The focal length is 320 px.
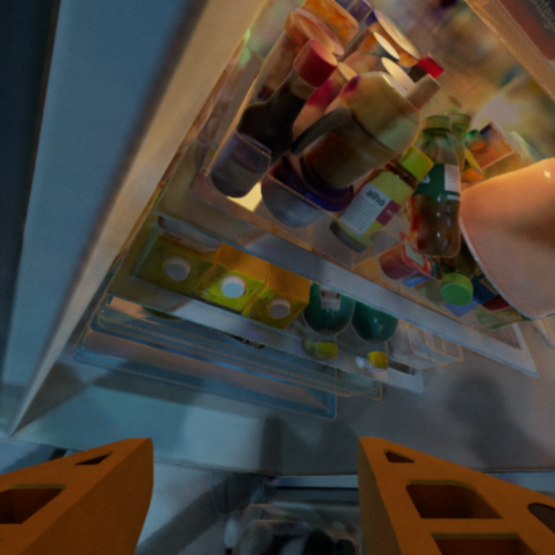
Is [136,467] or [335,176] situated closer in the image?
[136,467]

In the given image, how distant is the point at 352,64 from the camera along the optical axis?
282mm

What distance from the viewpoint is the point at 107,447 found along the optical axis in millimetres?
80

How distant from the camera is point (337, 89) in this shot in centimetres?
24.7

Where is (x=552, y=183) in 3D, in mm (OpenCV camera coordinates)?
(262, -99, 262)

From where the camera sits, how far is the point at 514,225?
0.939ft

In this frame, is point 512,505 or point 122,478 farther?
point 122,478

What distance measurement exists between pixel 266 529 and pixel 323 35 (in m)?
0.930

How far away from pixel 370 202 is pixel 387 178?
0.096 feet

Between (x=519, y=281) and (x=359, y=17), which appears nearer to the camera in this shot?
(x=519, y=281)

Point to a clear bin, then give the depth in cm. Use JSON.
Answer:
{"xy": [338, 240], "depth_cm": 30.7}

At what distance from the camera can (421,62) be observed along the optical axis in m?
0.325

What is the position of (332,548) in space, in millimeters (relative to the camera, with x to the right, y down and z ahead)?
(109, 413, 715)

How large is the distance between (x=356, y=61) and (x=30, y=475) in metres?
0.366

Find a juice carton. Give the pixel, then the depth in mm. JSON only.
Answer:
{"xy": [275, 309], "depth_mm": 475}

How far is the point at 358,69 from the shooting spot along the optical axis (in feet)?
0.924

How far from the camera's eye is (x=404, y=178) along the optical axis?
28.2cm

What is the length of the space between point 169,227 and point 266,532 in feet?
2.387

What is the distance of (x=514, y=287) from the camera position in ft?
1.015
